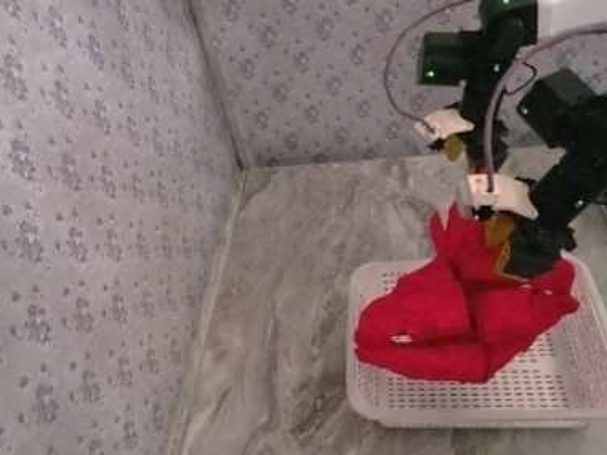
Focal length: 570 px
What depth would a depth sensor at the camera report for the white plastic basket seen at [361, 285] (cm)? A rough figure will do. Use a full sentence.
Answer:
From the viewpoint of this photo, the white plastic basket seen at [361, 285] is 91 centimetres away.
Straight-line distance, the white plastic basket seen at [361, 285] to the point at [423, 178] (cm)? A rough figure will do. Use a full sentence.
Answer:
Measured in 3D, the distance from the white plastic basket seen at [361, 285] to the point at [423, 178] is 38 centimetres.
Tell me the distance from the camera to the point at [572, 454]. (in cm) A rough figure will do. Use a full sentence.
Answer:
Relative to the camera, the point at [572, 454] sits at a depth of 76 centimetres.
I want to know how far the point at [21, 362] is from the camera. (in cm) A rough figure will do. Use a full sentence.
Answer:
From the viewpoint of this photo, the point at [21, 362] is 57 centimetres away.
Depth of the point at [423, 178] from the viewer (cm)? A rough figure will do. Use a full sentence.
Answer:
The z-distance from the camera to the point at [423, 178] is 120 centimetres.
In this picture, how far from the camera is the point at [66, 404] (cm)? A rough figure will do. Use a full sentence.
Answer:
From the look of it, the point at [66, 404] is 64 centimetres from the camera.
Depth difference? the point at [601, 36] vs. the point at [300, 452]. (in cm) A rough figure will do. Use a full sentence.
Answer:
With the point at [300, 452] set to zero depth, the point at [601, 36] sits at 27 centimetres.
